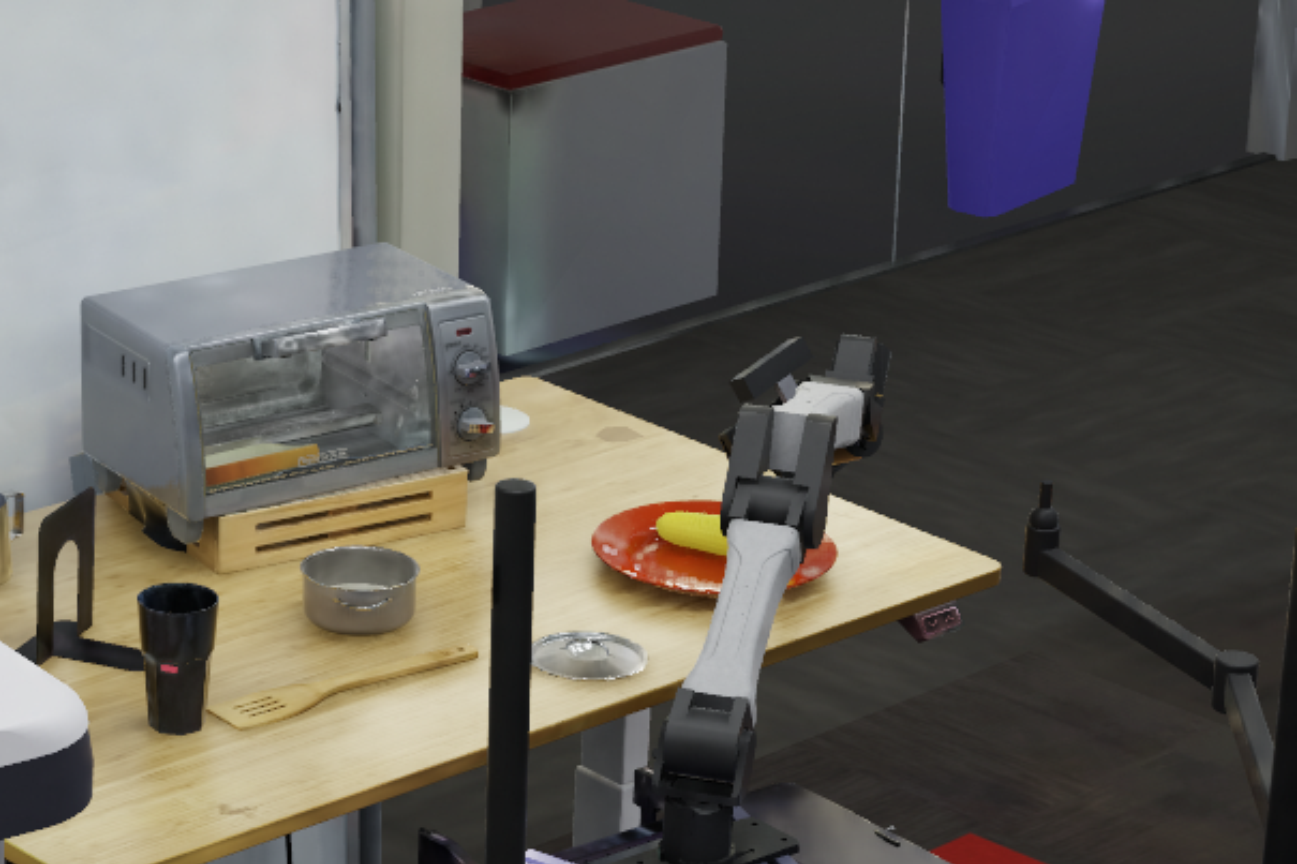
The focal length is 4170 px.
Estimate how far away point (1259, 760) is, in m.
3.62
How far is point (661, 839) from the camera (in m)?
3.85
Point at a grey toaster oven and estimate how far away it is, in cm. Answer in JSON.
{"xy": [371, 339], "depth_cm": 428.7}
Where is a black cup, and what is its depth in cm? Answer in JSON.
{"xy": [170, 657], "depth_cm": 388.8}
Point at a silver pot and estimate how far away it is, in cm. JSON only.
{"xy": [361, 590], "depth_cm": 413.0}
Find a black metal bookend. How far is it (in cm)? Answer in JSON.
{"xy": [63, 639], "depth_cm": 412.6}
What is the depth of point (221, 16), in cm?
453.7
